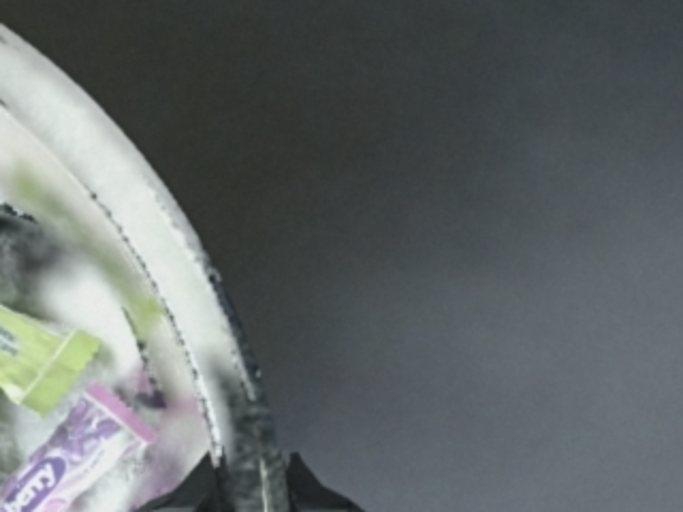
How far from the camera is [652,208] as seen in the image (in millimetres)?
276

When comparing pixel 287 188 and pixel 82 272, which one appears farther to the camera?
pixel 287 188

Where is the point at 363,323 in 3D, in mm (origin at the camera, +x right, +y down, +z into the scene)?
(7, 22, 308)

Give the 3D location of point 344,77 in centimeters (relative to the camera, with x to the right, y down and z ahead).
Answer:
(0.1, -5.6, 29.2)

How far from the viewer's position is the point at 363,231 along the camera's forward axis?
0.30m

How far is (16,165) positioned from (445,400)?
0.15m

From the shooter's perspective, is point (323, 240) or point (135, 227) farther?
point (323, 240)

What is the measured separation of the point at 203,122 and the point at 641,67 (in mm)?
136

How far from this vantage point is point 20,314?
10.97 inches

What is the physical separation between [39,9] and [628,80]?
0.638 ft

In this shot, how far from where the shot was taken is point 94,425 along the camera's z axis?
0.27m

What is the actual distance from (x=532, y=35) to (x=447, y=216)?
0.06m

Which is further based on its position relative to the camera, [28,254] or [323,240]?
[323,240]

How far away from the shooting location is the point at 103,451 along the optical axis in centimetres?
27.3

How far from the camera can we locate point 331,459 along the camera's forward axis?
0.32 meters

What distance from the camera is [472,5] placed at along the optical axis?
0.908ft

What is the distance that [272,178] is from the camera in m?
0.31

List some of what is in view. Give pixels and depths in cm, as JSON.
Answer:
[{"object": "green candy", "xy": [11, 348], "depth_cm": 27.0}]
